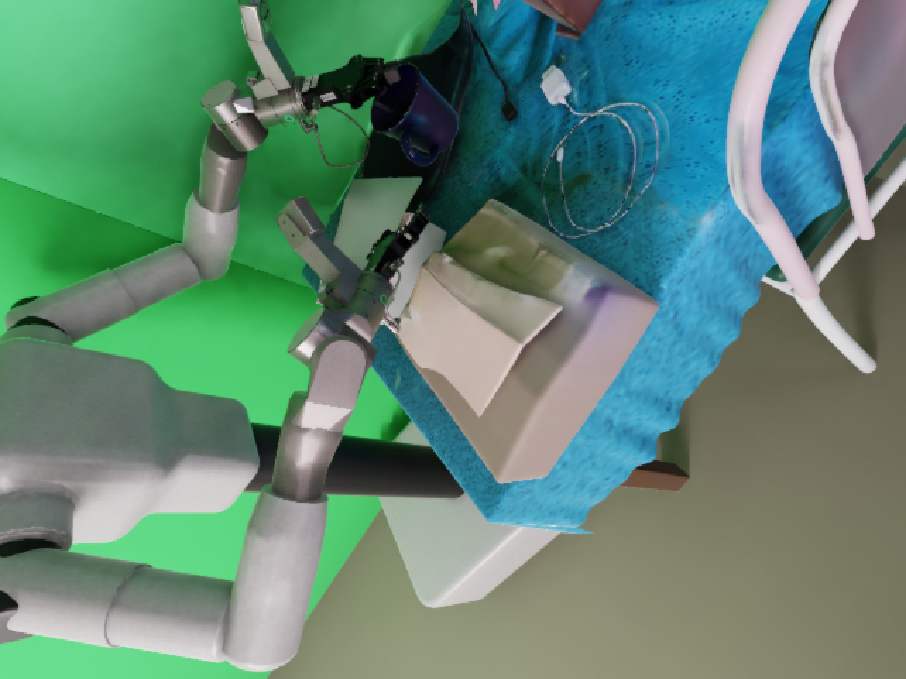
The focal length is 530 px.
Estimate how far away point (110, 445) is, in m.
0.735
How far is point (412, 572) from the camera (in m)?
1.448
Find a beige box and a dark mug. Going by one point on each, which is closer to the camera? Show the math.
Beige box: pixel (563, 331), depth ≈ 61.5 cm
Dark mug: pixel (402, 103), depth ≈ 79.3 cm
Comparison: 61.5 < 79.3
Closer to the camera: beige box
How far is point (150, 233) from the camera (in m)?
1.046
